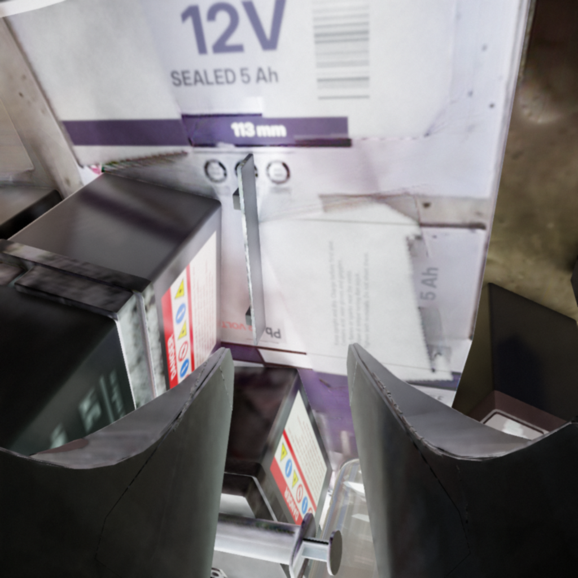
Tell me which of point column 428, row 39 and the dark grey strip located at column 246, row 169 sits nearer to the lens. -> point column 428, row 39
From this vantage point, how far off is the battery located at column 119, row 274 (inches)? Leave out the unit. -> 7.3
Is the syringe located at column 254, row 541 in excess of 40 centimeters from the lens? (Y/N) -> N
